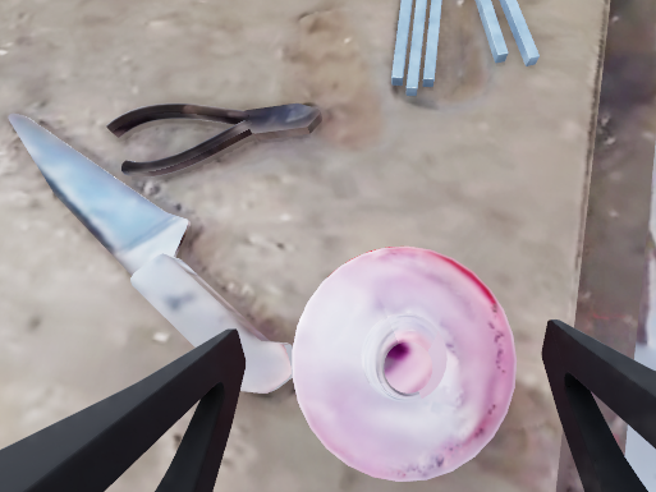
(1) Distance of point column 152, row 300 from the lens? Roughly is fine.
Solution: Estimated at 0.27 m.
(2) the knife seen at column 87, row 183 or point column 448, row 318 nearer to camera
Solution: Point column 448, row 318 sits closer.
(3) Depth of point column 104, row 403 from the viewer? Roughly is fine.
Solution: It's about 0.08 m away.
